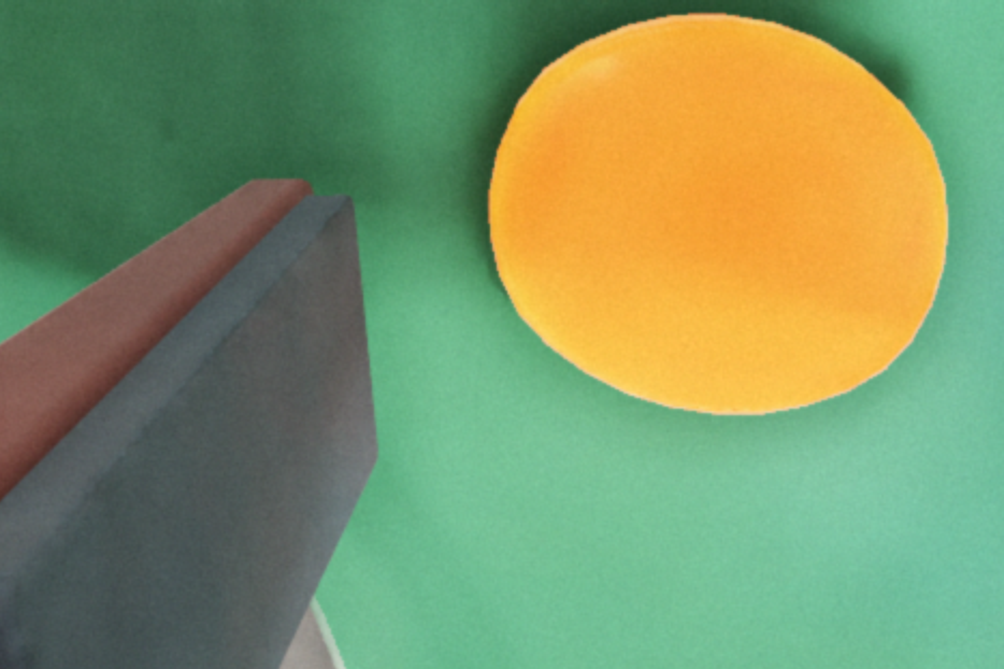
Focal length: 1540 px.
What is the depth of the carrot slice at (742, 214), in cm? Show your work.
True size ≈ 3.8 cm
Endpoints: (490, 214), (947, 214)
Size in the image = 947 - 490 = 457 px
Depth = focal length · true size / size in the image = 1540 · 3.8 / 457 = 12.8 cm
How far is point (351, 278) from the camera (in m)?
0.103
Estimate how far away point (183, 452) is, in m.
0.068
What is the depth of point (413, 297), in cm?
13.8
